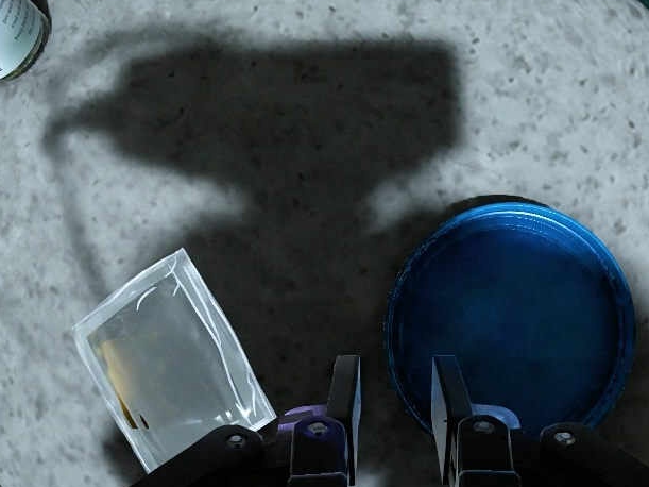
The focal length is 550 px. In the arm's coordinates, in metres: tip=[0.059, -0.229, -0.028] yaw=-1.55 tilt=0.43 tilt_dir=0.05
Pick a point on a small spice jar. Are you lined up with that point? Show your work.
Small spice jar: at (1, 37)
Where the gripper would land: (397, 377)
Error right in the picture ≈ -0.177 m
Error up in the picture ≈ 0.143 m
Picture right, in the arm's axes = (cos(yaw), sin(yaw)) = (cos(-1.55), sin(-1.55)) = (0.021, -1.000)
Picture up, in the arm's axes = (-sin(yaw), cos(yaw)) = (1.000, 0.021)
Move = error right · picture right + error up · picture up = -0.177 · (0.021, -1.000) + 0.143 · (1.000, 0.021) = (0.139, 0.180) m
Target = tip + move = (0.059, -0.229) + (0.139, 0.180) = (0.198, -0.049) m
Length of the move = √(0.139² + 0.180²) = 0.227 m
Lined up (within 0.02 m)? 0.227 ≥ 0.02, so no
